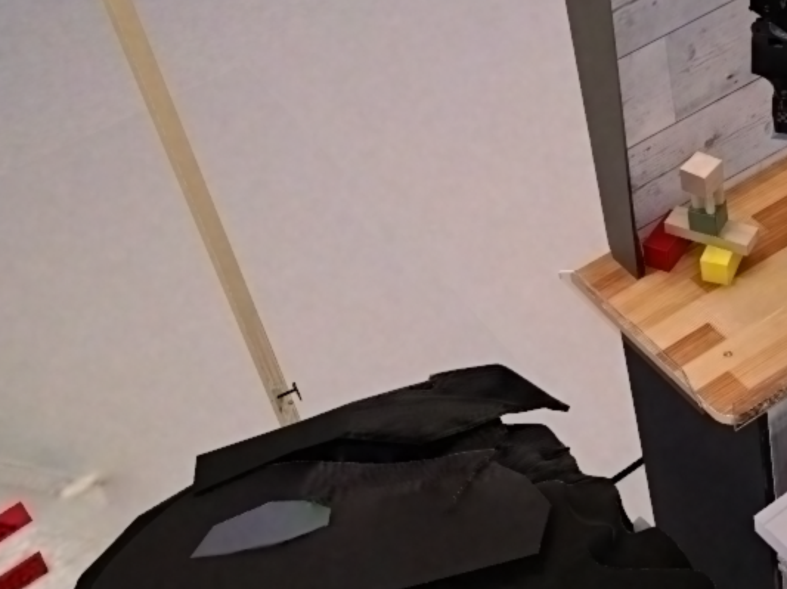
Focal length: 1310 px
Q: The wooden cube at column 696, row 177 — how wide is it in reality?
A: 0.04 meters
Q: Give the 3D distance separating the plain wooden plank at column 678, row 223 and the wooden cube at column 696, row 177.
a) 0.08 meters b) 0.02 meters c) 0.18 meters d) 0.04 meters
A: a
Q: From where this photo was taken, how far away is the black jacket at column 434, row 496?
a) 0.62 meters b) 1.14 meters
A: b
